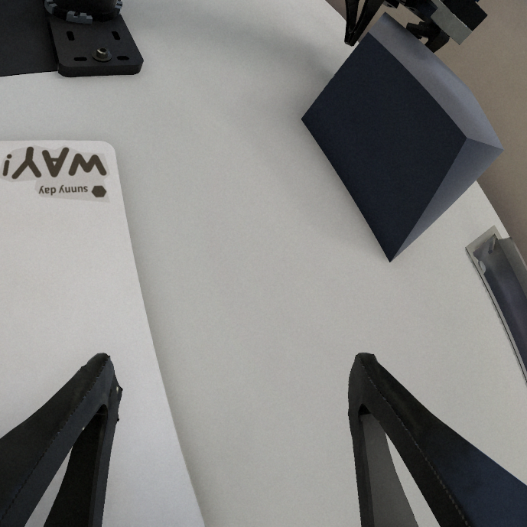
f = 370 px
From the camera's perspective on the wrist, up or down to point at the spot at (371, 91)? Tell me briefly. Needs to go up.
Should the arm shift up or down, in the image from its camera, to be aimed at the dark box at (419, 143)? Use a full sentence. It has to go up to point at the dark box.
Determine the vertical component, in the gripper camera image, of the spot at (463, 93)'s offset from the gripper's pointing line. Answer in centimetres. Tell me briefly. Target offset 5.1 centimeters up.
Give the straight-line distance between the spot at (94, 206) and the tool tip. Answer in centimetres. Tell me briefly. The fingertips are 12.4 centimeters from the spot at (94, 206).
Estimate how much forward motion is left before the fingertips draw level with the dark box. Answer in centimetres. Tell me briefly. Roughly 18.5 centimeters.
How far must the jaws travel forward to reach the level of the spot at (371, 91), in centimetres? Tell me briefly. About 22.1 centimeters, forward only.
What left-right shift would put the TCP in line with the dark box, in centimetres? Tell me briefly. 14.4 centimeters right.
how far sideways is the spot at (371, 91) from the tool tip
Answer in centimetres. Tell me briefly. Roughly 11.2 centimeters right for the spot at (371, 91).
